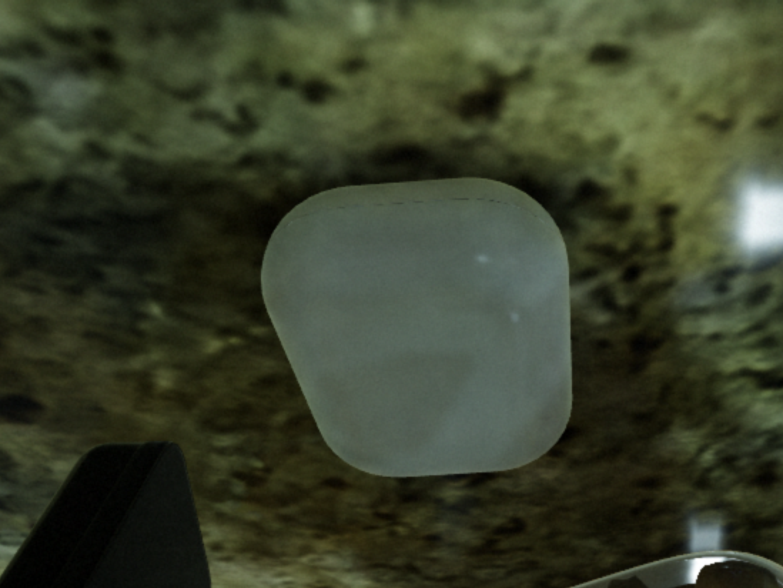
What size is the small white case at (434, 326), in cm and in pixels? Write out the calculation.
True size ≈ 4.1 cm
Edges: (279, 337), (570, 318)
Size in the image = √((570 - 279)² + (337 - 318)²) = 292 px
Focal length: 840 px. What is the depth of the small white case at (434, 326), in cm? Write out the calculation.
Distance from the camera = focal length · true size / size in the image = 840 · 4.1 / 292 = 11.8 cm
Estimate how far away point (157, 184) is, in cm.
12.3
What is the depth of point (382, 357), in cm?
11.9
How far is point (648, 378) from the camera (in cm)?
16.2
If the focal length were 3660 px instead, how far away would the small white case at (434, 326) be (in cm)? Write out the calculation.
Distance from the camera = focal length · true size / size in the image = 3660 · 4.1 / 292 = 51.4 cm
